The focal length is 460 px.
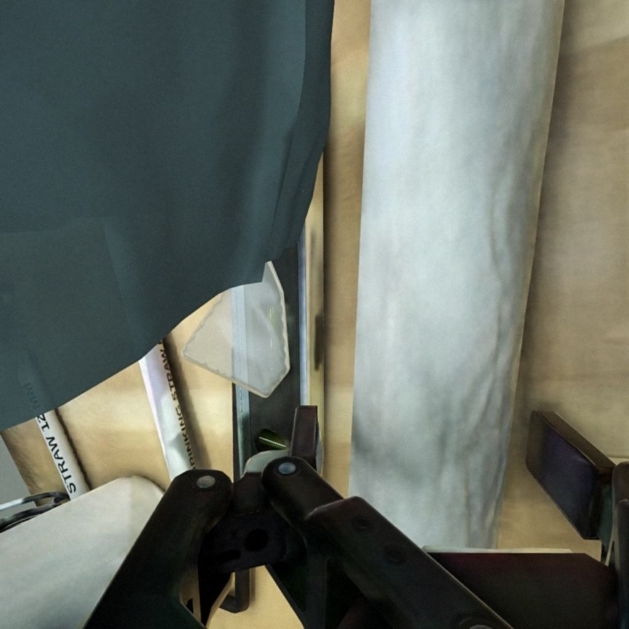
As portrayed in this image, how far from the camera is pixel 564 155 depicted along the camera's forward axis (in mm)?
149

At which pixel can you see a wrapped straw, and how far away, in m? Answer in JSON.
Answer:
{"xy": [182, 450], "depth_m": 0.248}

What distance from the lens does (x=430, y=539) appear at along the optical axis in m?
0.142

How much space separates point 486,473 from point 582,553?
52mm

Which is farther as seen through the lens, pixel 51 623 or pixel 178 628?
pixel 51 623

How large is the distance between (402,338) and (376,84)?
2.84 inches

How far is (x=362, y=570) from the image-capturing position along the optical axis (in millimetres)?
75

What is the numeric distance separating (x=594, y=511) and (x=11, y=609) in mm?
232

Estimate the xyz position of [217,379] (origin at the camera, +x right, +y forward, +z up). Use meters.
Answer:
(-0.052, 0.247, -0.035)

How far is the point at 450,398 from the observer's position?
0.429ft

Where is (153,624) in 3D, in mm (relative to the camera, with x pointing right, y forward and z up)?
(-24, 68, -46)

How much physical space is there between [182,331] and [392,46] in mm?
181

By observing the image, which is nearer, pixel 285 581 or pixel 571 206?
pixel 285 581

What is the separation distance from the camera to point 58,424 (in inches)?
12.94

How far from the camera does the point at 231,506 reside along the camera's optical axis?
0.104 metres

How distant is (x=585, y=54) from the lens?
14.2 cm

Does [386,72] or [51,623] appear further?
[51,623]

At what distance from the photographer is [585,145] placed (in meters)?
0.146
